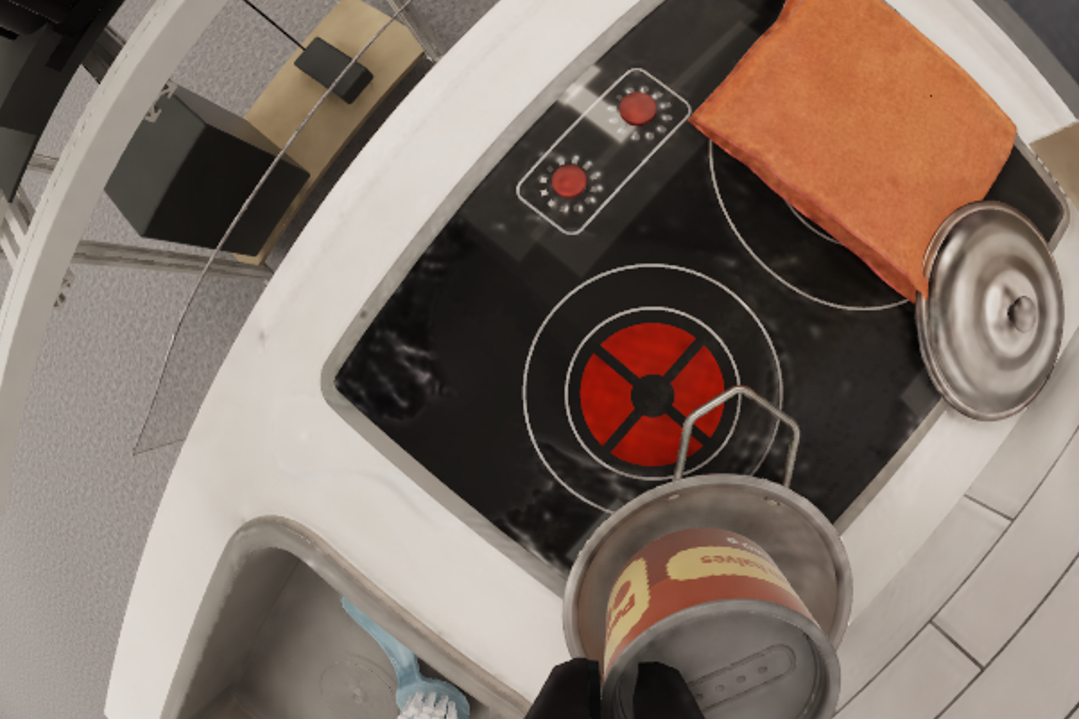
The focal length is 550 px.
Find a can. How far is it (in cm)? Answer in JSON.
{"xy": [690, 571], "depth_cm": 14.8}
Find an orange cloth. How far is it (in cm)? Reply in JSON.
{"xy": [873, 167], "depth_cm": 16.8}
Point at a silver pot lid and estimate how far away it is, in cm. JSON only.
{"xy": [975, 345], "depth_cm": 17.5}
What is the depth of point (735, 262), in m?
0.18
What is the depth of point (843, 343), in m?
0.19
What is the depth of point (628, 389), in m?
0.19
